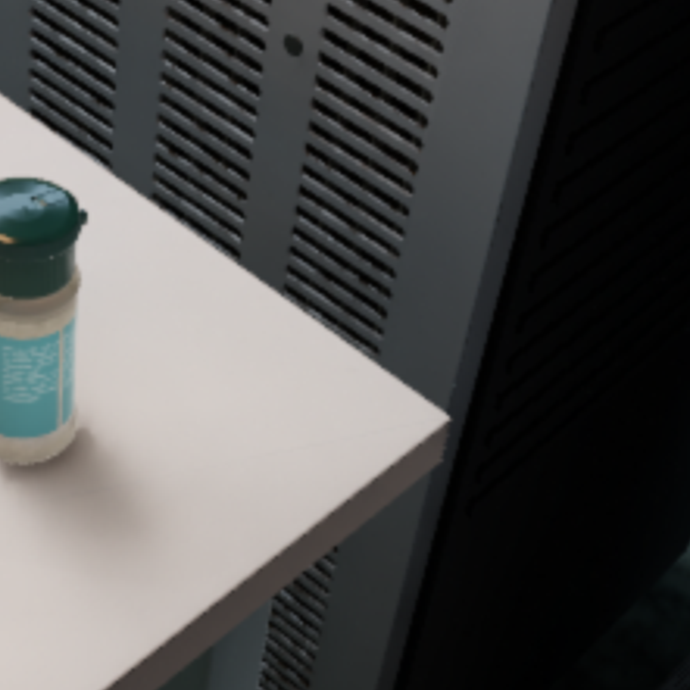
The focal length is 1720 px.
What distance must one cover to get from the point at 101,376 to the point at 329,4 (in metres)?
0.29

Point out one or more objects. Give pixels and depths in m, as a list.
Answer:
- small seasoning bottle (29,394): 0.586 m

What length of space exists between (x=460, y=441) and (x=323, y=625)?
207 mm

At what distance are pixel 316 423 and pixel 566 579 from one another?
0.70 metres

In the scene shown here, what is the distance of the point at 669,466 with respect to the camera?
1.36 metres

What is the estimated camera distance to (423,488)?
97.1 centimetres

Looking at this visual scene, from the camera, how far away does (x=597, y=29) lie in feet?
2.59

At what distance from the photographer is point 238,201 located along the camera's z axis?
37.80 inches

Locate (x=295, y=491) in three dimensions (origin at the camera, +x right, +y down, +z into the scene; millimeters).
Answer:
(-18, 53, 616)

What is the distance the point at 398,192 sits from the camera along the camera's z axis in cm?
87.1

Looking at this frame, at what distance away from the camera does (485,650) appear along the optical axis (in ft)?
4.03

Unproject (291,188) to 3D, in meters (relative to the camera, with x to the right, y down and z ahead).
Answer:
(-0.028, -0.084, 0.925)

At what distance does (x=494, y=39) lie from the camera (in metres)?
0.78

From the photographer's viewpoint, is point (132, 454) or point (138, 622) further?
point (132, 454)

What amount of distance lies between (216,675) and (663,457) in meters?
0.68

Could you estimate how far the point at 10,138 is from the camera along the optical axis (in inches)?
29.15
